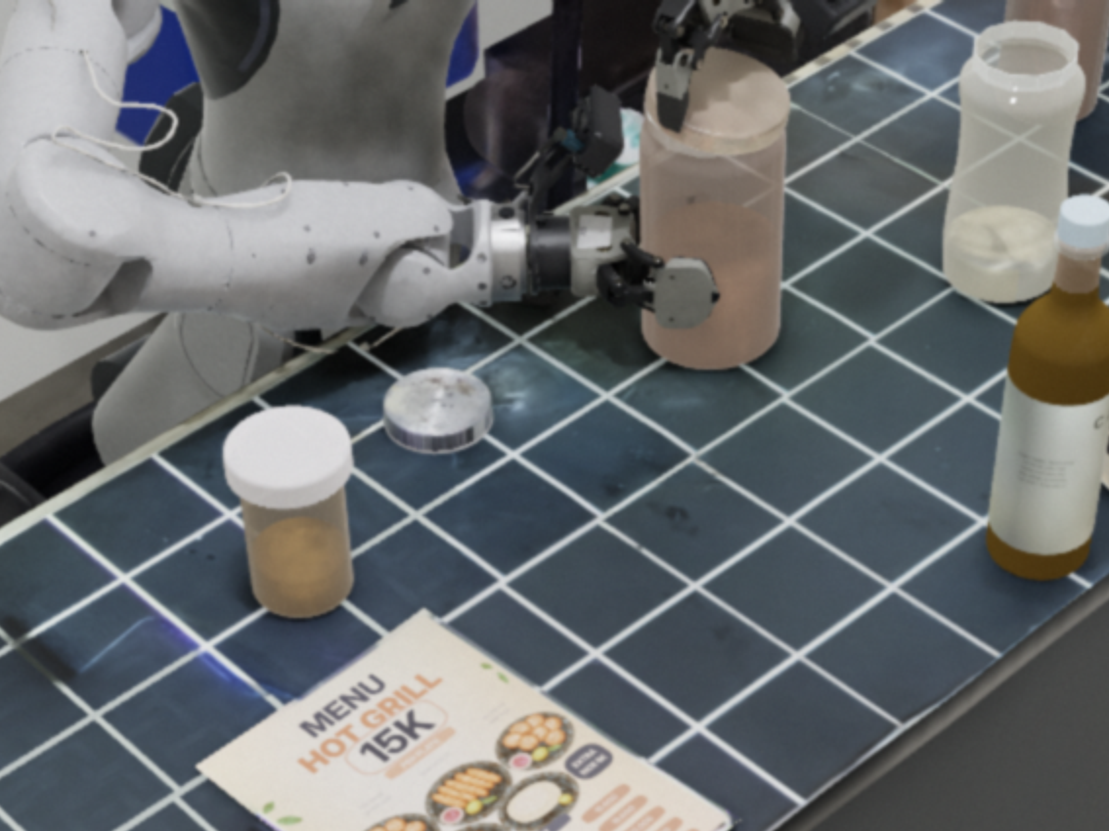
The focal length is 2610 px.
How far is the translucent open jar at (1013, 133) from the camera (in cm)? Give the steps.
Actual span ≈ 21.8 cm
Opposite edges: (987, 300), (1032, 21)
Apparent span = √((1032 − 987)² + (300 − 21)²) = 283 px
Distance = focal length × actual span / apparent span = 2610 × 21.8 / 283 = 201.1 cm
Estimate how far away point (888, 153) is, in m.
2.24
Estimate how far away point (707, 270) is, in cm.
196.3
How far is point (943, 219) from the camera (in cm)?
216.5
